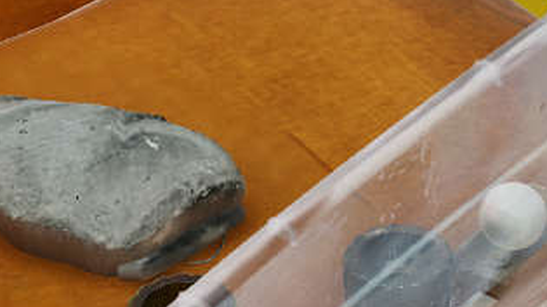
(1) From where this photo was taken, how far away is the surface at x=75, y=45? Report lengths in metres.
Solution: In camera coordinates, the surface at x=75, y=45 has a depth of 1.33 meters.
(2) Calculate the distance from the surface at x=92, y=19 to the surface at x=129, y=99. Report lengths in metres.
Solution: The straight-line distance between the surface at x=92, y=19 and the surface at x=129, y=99 is 0.11 meters.
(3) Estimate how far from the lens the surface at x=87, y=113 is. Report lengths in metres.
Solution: The distance between the camera and the surface at x=87, y=113 comes out to 1.16 meters.
